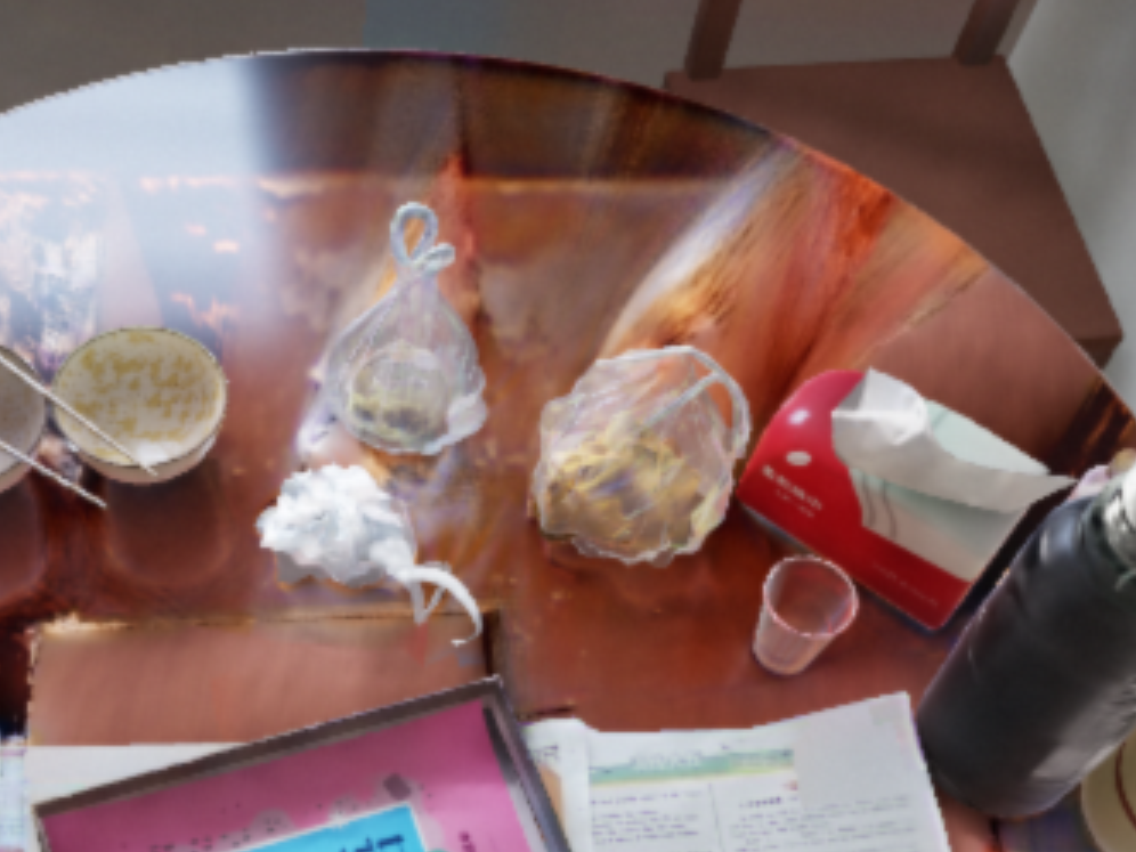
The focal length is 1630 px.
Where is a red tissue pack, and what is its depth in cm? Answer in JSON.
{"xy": [925, 528], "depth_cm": 106.7}
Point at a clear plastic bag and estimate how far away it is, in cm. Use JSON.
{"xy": [415, 388], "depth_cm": 111.8}
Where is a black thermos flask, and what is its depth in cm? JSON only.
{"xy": [987, 744], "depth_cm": 101.2}
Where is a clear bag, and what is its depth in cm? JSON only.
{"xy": [665, 439], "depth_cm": 109.1}
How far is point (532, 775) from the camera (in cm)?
102.8
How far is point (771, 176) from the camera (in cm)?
133.4
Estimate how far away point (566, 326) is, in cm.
124.3
